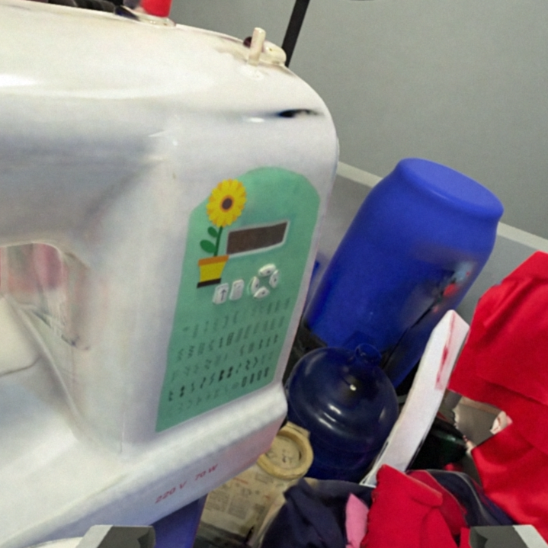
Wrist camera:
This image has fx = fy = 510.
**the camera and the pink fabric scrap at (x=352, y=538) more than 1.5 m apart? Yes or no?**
No

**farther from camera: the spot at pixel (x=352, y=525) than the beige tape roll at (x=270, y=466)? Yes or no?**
No

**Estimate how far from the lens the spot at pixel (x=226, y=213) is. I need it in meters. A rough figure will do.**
0.27 m

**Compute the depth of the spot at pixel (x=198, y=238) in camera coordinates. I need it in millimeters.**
268 mm

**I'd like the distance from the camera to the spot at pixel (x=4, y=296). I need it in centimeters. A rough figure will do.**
39 cm

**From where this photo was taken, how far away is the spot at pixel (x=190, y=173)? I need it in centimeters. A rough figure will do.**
25 cm

